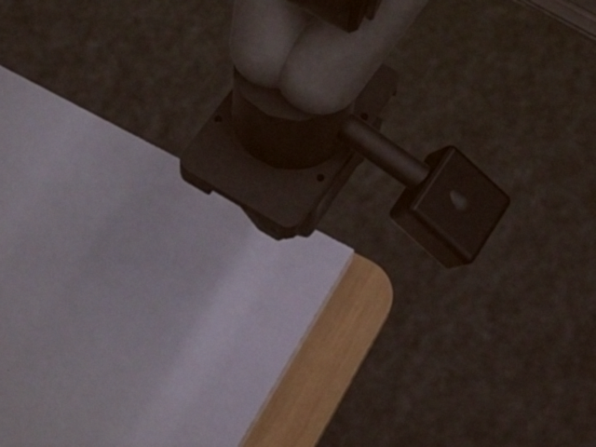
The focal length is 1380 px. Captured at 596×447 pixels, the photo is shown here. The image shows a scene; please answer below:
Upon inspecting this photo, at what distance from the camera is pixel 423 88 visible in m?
1.648

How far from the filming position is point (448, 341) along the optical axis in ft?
5.025

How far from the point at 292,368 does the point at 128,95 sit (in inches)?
31.16

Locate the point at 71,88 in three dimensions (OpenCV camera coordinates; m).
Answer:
(-0.269, -0.160, 1.640)

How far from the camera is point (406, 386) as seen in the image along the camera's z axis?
4.960 ft

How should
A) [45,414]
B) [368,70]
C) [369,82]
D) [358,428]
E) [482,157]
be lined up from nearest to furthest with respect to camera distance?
[368,70]
[369,82]
[45,414]
[358,428]
[482,157]

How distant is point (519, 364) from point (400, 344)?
132 millimetres

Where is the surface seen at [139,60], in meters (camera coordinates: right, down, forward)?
(-0.190, -0.196, 1.656)

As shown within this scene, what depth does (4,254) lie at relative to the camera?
35.94 inches

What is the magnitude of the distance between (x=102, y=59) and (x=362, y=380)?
1.636 feet

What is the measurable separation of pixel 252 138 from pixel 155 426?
0.300m

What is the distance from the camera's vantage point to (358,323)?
92.6 centimetres

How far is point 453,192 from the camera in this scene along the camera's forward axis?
0.630 metres

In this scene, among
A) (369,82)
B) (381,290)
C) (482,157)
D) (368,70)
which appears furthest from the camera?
(482,157)

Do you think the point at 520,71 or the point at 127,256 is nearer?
the point at 127,256

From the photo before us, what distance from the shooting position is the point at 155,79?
164.6 cm

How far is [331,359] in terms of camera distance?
916 mm

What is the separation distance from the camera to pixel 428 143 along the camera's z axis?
63.82 inches

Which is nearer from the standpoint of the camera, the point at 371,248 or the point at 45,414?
the point at 45,414

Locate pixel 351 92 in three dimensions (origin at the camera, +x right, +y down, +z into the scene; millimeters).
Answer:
(23, -57, 599)

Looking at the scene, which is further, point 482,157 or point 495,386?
point 482,157

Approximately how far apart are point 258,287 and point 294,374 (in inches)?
2.46

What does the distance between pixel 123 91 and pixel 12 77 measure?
0.681m
